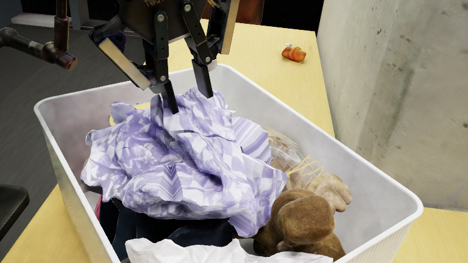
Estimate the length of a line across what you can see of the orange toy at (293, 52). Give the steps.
Physical size ~ 5.9 cm
Endpoints: (284, 48), (304, 58)
Size in the image = sqrt((304 - 284)**2 + (58 - 48)**2) = 22 px
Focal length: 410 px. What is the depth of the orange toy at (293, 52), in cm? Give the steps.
Depth = focal length * physical size / size in the image = 410 * 5.9 / 22 = 110.0 cm
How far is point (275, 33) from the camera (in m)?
1.278
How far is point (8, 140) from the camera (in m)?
1.927
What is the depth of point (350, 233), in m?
0.500
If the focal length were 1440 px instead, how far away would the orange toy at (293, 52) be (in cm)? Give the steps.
Depth = focal length * physical size / size in the image = 1440 * 5.9 / 22 = 386.2 cm
